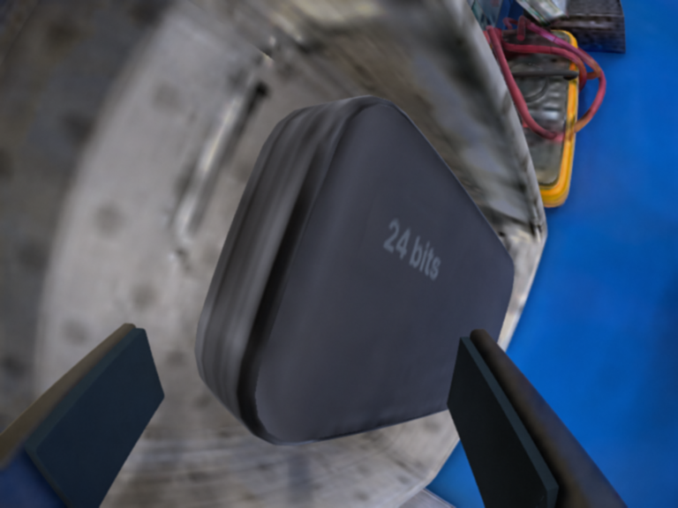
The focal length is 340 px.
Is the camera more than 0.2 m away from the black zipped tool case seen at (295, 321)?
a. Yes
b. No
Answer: b
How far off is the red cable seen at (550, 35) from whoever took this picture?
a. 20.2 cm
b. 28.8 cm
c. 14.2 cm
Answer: a
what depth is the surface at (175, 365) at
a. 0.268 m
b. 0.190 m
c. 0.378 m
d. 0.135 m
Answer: d
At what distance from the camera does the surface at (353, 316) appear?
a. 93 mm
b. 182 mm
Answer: a
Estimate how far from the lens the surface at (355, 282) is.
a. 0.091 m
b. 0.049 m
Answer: a
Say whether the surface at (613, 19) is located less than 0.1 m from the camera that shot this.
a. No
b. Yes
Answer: a
